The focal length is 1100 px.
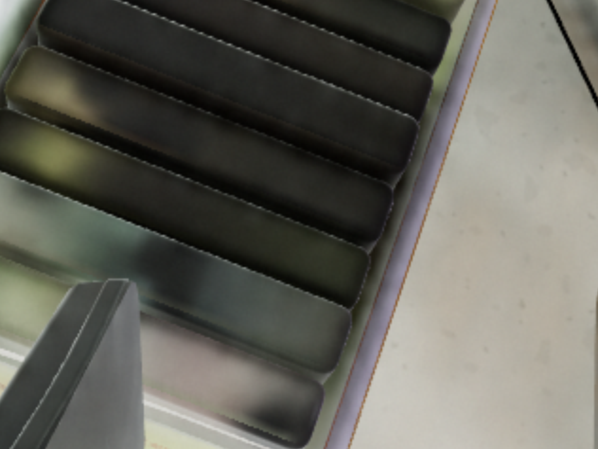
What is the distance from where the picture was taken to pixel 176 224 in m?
0.214

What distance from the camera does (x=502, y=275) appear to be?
0.340 metres

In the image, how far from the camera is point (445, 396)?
325 mm

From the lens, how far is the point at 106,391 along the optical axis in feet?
0.324

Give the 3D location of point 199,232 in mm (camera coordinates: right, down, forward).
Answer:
(-19, 1, 214)

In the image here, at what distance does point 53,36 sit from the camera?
0.220m

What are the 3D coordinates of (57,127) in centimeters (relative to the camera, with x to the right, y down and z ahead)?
(-4.7, -1.9, 21.9)

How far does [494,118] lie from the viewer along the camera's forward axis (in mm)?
358

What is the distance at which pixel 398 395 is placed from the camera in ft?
1.059

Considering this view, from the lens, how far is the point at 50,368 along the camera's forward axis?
0.091 meters

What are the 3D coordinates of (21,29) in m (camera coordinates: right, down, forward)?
(-0.057, -0.041, 0.229)

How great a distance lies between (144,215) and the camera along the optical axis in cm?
21.4

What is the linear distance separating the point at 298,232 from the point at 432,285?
0.413 feet

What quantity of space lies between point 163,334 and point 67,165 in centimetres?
3.9
